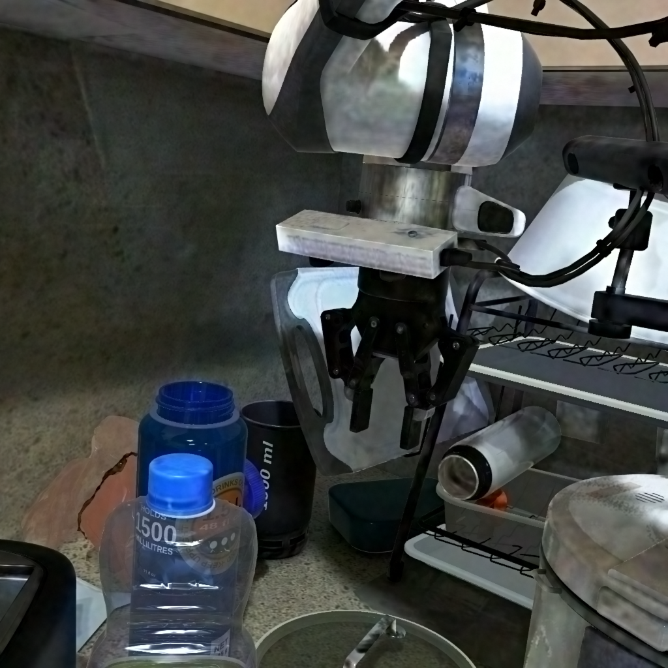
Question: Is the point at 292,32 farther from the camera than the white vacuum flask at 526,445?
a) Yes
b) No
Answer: b

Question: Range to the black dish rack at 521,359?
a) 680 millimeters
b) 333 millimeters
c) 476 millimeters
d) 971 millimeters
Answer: d

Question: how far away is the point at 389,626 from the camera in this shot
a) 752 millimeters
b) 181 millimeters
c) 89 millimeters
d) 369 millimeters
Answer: a

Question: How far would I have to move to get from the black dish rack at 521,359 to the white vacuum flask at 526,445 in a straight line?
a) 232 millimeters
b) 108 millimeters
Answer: b

